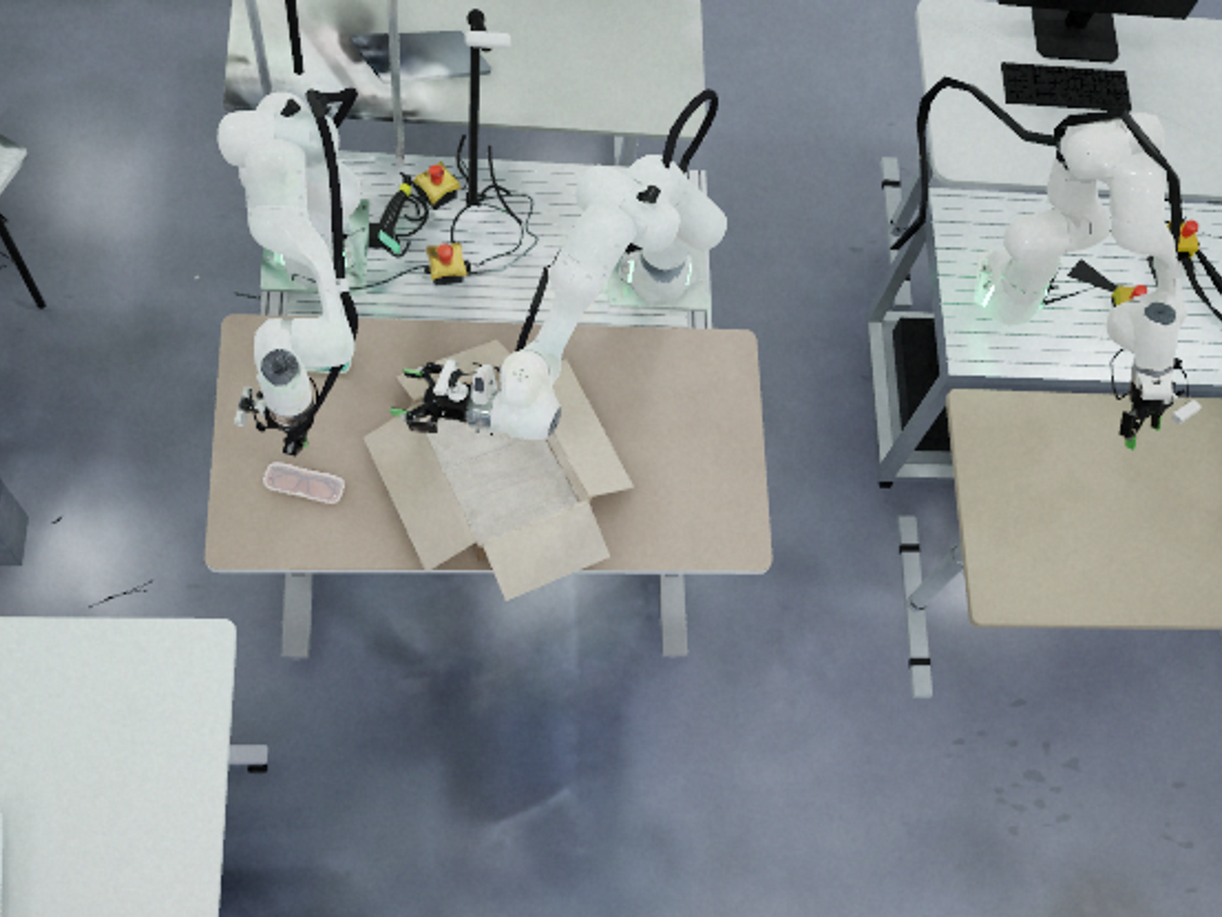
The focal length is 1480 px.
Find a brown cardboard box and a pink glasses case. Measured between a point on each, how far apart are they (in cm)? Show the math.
Brown cardboard box: at (436, 533), depth ≈ 308.6 cm
Pink glasses case: at (290, 473), depth ≈ 311.1 cm
Offset in the image plane ≈ 33.6 cm
Depth offset = 311.1 − 308.6 = 2.5 cm
Total distance = √(offset in the image plane² + depth offset²) = √(33.6² + 2.5²) = 33.7 cm
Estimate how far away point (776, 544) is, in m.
4.240
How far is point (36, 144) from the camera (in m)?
4.322
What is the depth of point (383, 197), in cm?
358.3
